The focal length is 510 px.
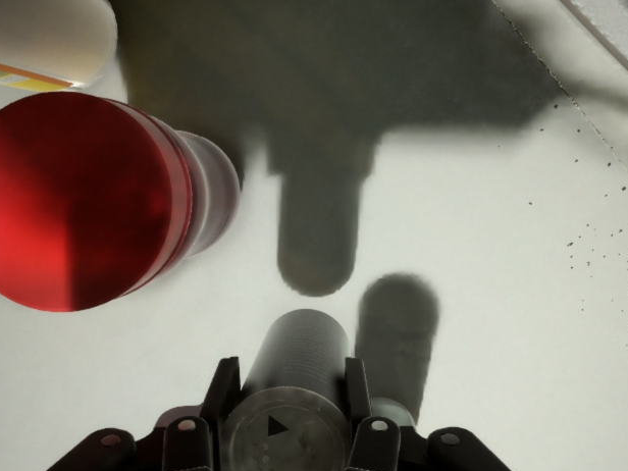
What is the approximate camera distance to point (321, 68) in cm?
26.4

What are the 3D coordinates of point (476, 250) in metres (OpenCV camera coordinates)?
(0.088, 0.008, 0.274)

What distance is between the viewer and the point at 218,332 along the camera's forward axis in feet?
0.934

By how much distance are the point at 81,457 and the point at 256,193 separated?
0.167 meters

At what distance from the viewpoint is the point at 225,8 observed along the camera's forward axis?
0.261 metres

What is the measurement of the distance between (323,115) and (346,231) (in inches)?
2.46

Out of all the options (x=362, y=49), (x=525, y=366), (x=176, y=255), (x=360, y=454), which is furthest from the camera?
(x=525, y=366)

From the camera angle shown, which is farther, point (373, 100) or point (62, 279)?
point (373, 100)

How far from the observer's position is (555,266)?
274 mm

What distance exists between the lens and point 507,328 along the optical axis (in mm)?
280

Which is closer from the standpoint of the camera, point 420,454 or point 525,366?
point 420,454

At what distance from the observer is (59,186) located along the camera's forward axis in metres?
0.150

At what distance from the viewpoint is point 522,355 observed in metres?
0.281

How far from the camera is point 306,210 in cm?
27.4

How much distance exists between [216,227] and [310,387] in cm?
11.0

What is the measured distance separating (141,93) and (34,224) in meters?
0.137

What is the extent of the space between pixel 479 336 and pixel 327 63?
16.8 cm

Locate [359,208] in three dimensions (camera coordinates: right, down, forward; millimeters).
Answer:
(24, -14, 273)

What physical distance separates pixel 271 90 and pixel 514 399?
0.216 meters

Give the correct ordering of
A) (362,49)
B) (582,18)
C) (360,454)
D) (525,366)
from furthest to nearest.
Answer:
(525,366), (362,49), (582,18), (360,454)

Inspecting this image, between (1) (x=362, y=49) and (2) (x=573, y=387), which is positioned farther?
(2) (x=573, y=387)

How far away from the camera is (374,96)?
26.5cm

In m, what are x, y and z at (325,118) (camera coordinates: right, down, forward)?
(0.006, -0.061, 0.267)
